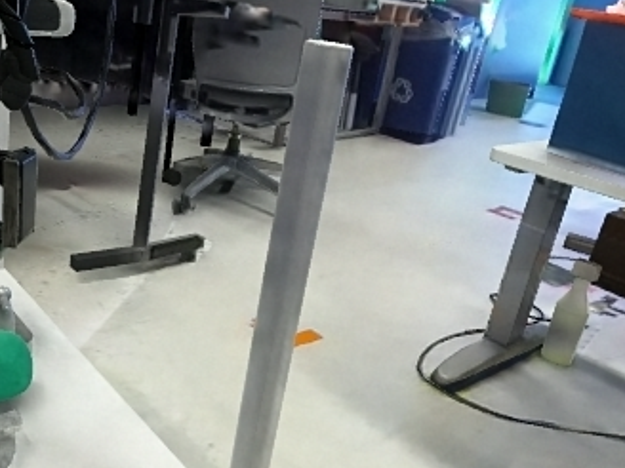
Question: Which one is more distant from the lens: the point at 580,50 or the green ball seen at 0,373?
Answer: The point at 580,50.

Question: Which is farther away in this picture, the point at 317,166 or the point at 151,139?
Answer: The point at 151,139.

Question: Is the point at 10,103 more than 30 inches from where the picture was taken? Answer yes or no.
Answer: No.

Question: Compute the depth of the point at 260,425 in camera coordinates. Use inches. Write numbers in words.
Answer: Sixteen inches.

